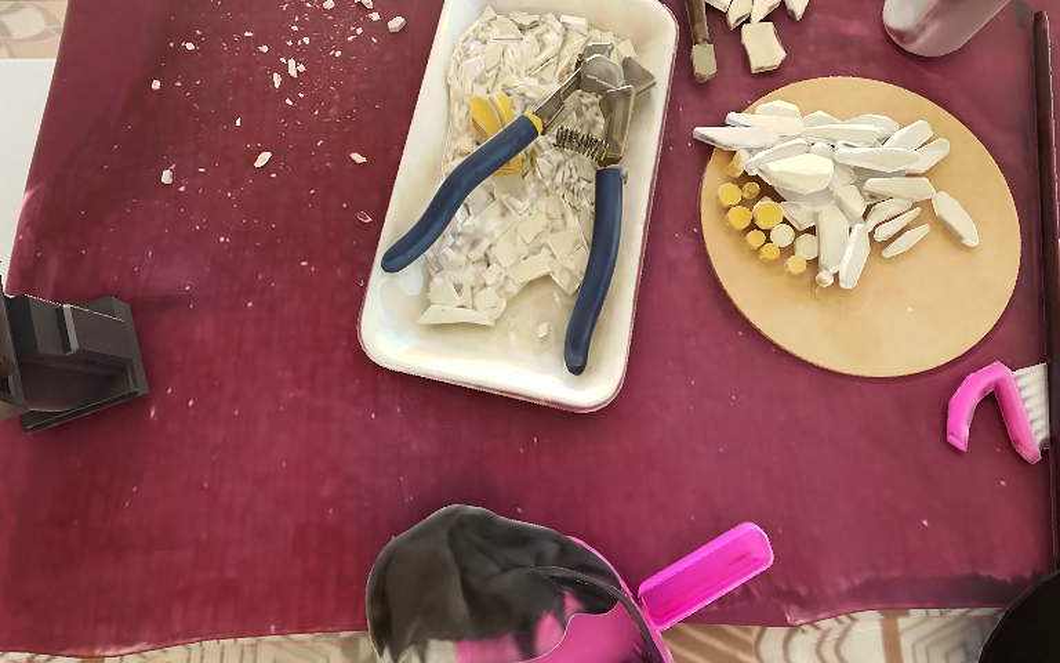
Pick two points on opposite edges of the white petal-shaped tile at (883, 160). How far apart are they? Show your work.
Real size ~ 5.3 cm
Edges: (836, 160), (920, 160)
Apparent size = 920 - 836 = 84 px
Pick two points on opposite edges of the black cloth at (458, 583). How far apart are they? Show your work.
Real size ~ 12.8 cm
Edges: (367, 583), (620, 583)
Apparent size = 620 - 367 = 253 px
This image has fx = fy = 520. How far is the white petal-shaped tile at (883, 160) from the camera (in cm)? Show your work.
Distance = focal length * real size / apparent size = 520 * 5.3 / 84 = 32.8 cm
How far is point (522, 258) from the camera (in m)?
0.325
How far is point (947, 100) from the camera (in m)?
0.359
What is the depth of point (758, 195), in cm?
34.0
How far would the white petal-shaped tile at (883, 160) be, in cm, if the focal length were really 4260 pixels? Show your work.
Distance = focal length * real size / apparent size = 4260 * 5.3 / 84 = 268.8 cm
